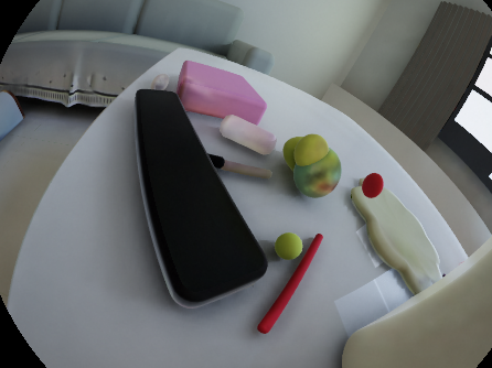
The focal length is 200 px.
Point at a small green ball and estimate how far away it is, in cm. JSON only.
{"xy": [285, 241], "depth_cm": 8.9}
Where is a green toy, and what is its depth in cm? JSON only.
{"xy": [312, 171], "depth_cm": 12.5}
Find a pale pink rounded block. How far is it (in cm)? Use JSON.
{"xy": [237, 125], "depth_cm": 14.9}
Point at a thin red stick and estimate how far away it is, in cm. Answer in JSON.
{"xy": [270, 318], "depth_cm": 6.3}
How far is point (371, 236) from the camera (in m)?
0.139
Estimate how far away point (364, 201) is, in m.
0.173
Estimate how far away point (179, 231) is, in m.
0.064
